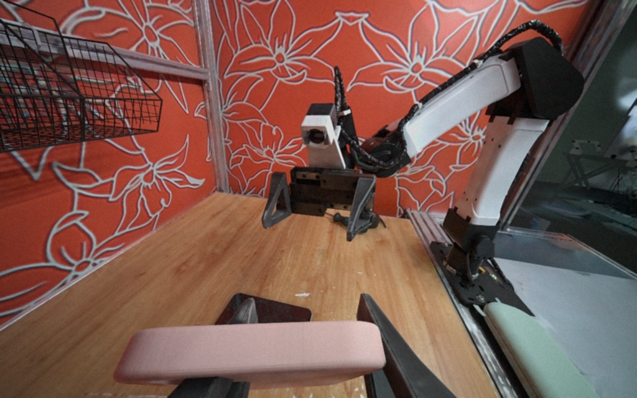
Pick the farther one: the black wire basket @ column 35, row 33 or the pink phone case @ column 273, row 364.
The black wire basket.
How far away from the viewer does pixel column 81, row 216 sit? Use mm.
405 millimeters.
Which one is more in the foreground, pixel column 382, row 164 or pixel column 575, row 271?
Pixel column 382, row 164.
